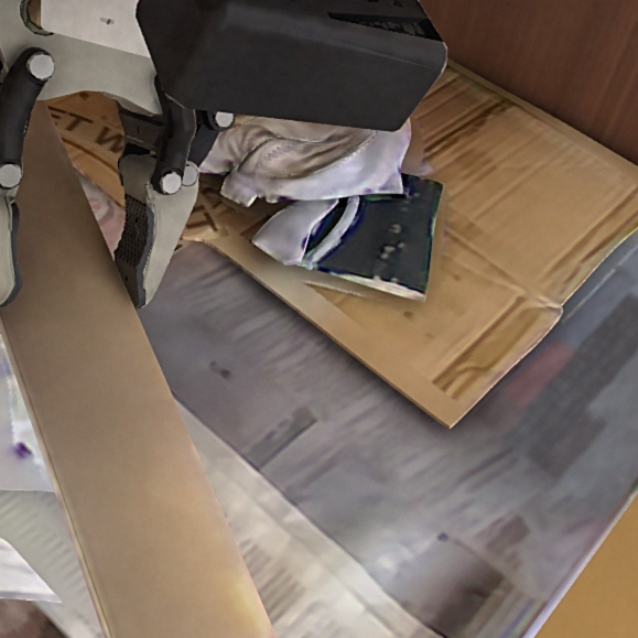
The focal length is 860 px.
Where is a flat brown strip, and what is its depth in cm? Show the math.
Location: (171, 529)
Edge pixels: (33, 429), (162, 373)
Apparent size = √((162 - 33)² + (429 - 373)²) = 141 px
Real size ≈ 4.6 cm
Distance from the camera = focal length × real size / apparent size = 860 × 4.6 / 141 = 28.1 cm
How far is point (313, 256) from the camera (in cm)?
43.5
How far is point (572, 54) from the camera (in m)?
0.547
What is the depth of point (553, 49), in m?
0.554
